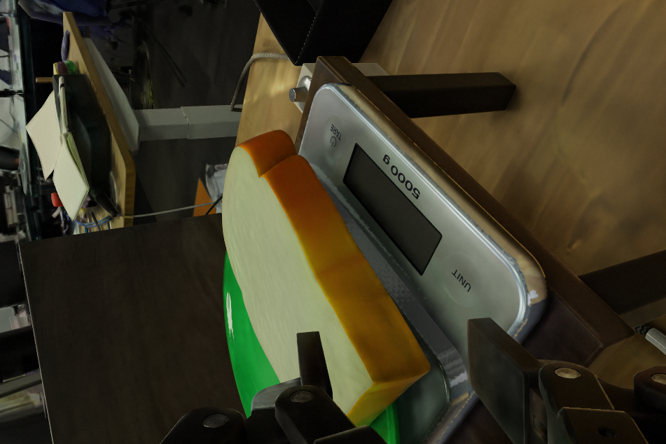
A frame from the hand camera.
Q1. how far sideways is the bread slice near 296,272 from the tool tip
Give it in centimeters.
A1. left by 2.8 centimeters

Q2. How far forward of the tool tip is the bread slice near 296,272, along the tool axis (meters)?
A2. ~0.047 meters

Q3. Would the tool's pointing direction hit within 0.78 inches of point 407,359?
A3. yep

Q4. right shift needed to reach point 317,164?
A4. nope

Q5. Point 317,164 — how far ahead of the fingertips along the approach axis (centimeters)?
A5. ~11.9 centimeters

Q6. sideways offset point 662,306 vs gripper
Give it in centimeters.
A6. right by 12.0 centimeters

